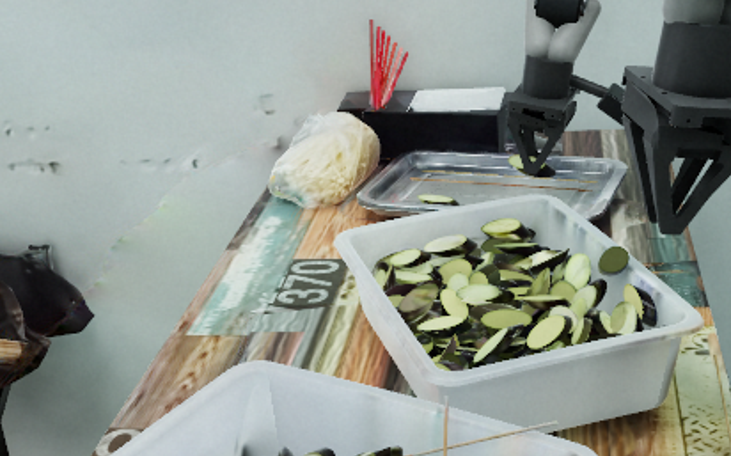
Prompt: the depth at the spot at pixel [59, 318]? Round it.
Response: 73 inches

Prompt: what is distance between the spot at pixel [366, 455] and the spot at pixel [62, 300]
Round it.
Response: 46 inches

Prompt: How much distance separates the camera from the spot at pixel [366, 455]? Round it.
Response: 33 inches

